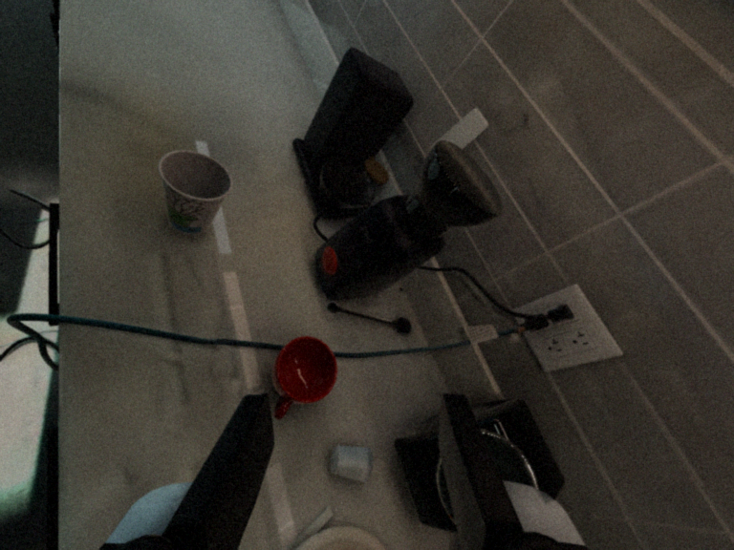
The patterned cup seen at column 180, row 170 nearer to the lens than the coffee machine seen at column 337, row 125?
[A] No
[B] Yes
[B]
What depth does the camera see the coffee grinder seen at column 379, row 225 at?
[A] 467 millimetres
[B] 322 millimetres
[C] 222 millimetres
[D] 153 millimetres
[A]
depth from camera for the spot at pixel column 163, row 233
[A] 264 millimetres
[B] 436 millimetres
[B]
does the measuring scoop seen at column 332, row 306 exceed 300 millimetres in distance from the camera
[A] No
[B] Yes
[B]
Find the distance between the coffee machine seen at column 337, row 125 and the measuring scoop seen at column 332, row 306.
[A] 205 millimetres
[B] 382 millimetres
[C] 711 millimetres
[B]
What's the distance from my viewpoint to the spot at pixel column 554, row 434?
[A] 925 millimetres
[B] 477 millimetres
[B]
